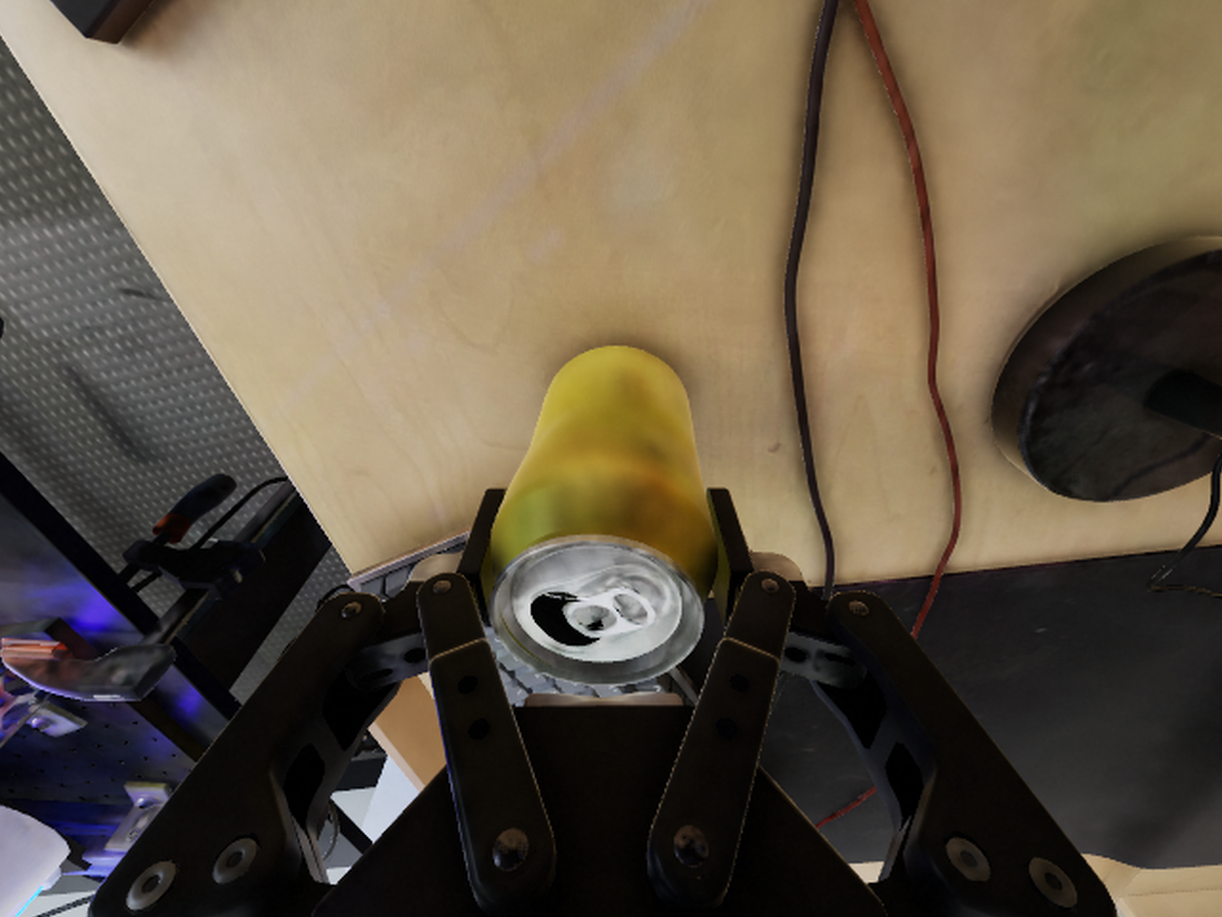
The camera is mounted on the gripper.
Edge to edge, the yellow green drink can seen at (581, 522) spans 6 cm.
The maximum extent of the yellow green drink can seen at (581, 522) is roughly 12 cm.
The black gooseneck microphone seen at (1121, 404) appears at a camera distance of 21 cm.
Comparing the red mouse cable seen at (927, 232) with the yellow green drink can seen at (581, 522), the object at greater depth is the red mouse cable.
